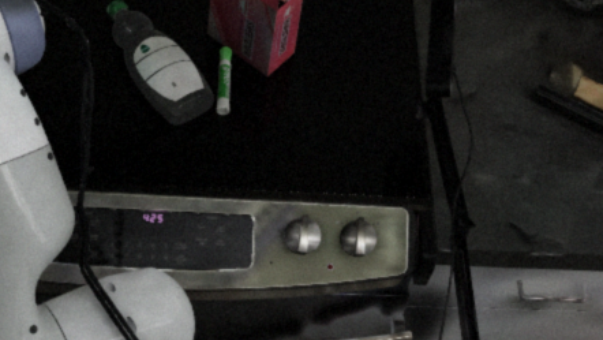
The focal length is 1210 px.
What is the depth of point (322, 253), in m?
1.691
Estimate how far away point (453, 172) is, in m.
1.675
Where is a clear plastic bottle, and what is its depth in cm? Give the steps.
Position in the image: (146, 48)
Edge pixels: (134, 81), (179, 47)
Size in pixels = √((179 - 134)² + (81 - 47)²) = 56 px
Real size ≈ 8.3 cm
Distance from the camera = focal length × real size / size in pixels = 1210 × 8.3 / 56 = 179.3 cm
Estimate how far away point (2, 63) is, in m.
1.105
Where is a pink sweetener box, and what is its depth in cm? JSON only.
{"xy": [273, 0], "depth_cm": 171.9}
